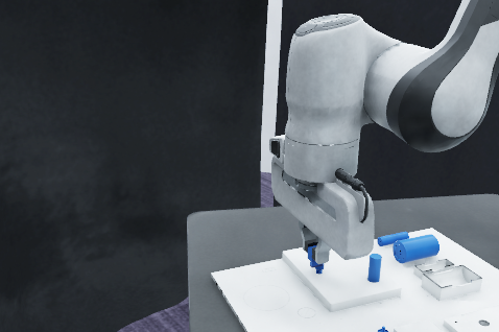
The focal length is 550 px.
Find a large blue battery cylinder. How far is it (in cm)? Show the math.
Location: (416, 249)
Endpoints: (393, 253), (438, 243)
Apparent span = sqrt((438 - 393)**2 + (253 - 243)**2) = 46 px
True span ~ 6.5 cm
Distance from the camera = focal length * true span / apparent span = 550 * 6.5 / 46 = 77.7 cm
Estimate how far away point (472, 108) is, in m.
0.54
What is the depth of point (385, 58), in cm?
60.5
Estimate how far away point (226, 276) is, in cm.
79.5
